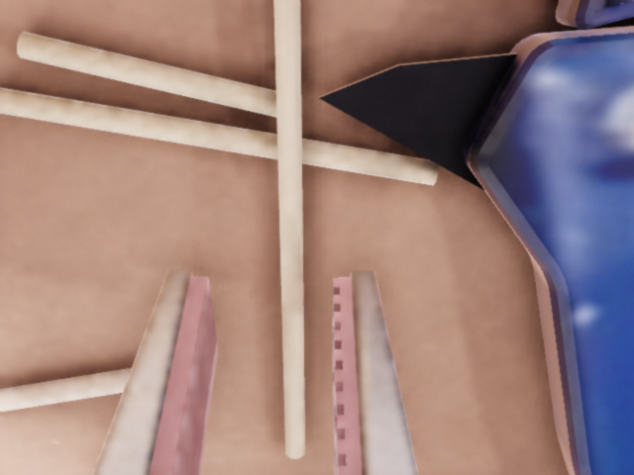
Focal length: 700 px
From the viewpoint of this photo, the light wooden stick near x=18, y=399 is 6 inches away.
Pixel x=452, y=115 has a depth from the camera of 5 inches.
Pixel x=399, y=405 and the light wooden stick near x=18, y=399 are 4 inches apart.
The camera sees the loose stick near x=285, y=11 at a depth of 4 inches.
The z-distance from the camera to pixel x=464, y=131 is 5 inches.
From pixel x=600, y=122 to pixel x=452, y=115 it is 1 inch.
